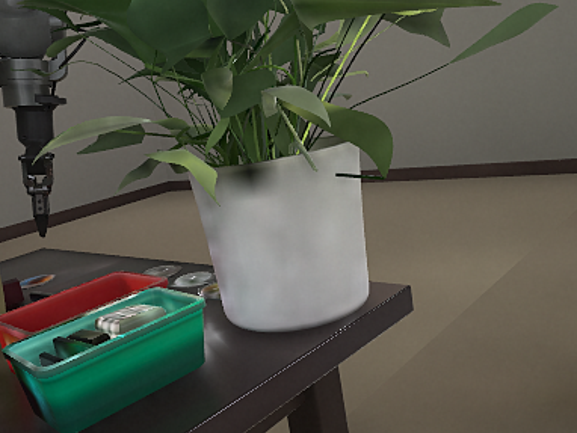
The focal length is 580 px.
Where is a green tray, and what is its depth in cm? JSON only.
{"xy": [101, 388], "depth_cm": 43.3}
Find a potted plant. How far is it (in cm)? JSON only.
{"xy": [280, 192], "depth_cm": 49.4}
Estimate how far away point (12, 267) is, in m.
1.038
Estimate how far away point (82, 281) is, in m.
0.857
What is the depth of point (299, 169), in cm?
49.1
